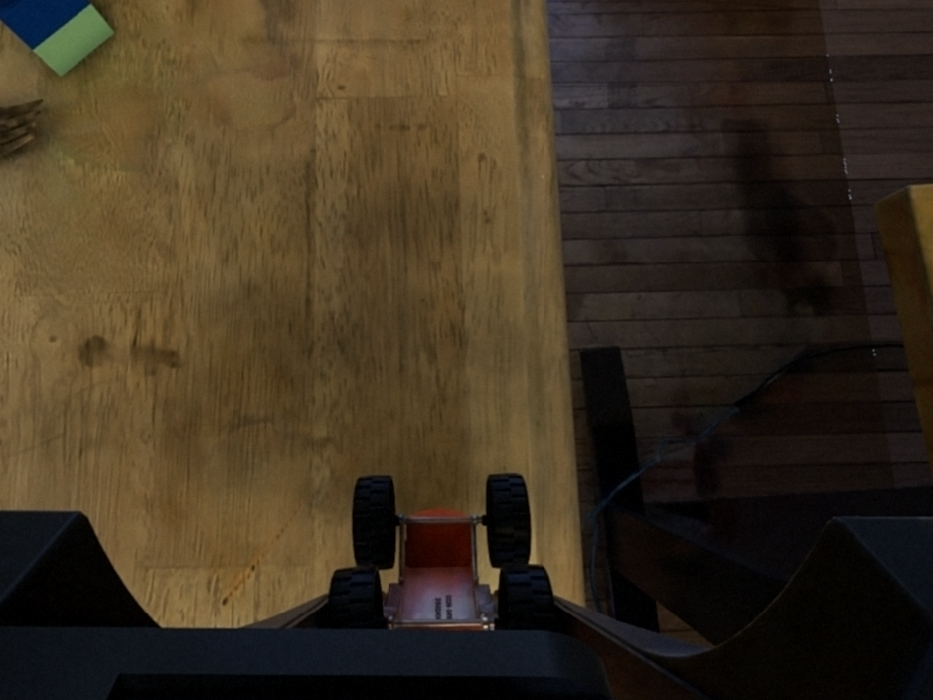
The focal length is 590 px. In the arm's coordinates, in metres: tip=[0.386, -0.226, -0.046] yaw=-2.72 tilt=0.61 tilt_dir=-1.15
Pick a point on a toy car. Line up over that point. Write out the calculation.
Toy car: pixel (432, 555)
Spot straight below the gripper: (437, 577)
Error right in the picture ≈ -0.002 m
Error up in the picture ≈ 0.006 m
Picture right, in the arm's axes = (cos(yaw), sin(yaw)) = (cos(-2.72), sin(-2.72)) = (-0.912, -0.409)
Picture up, in the arm's axes = (-sin(yaw), cos(yaw)) = (0.409, -0.912)
Move = error right × picture right + error up × picture up = -0.002 × (-0.912, -0.409) + 0.006 × (0.409, -0.912) = (0.004, -0.005) m
New position = tip + move = (0.386, -0.226) + (0.004, -0.005) = (0.390, -0.231) m
Distance to move = √(0.004² + (-0.005)²) = 0.006 m
Lined up to begin with (within 0.02 m)? 0.006 < 0.02, so yes
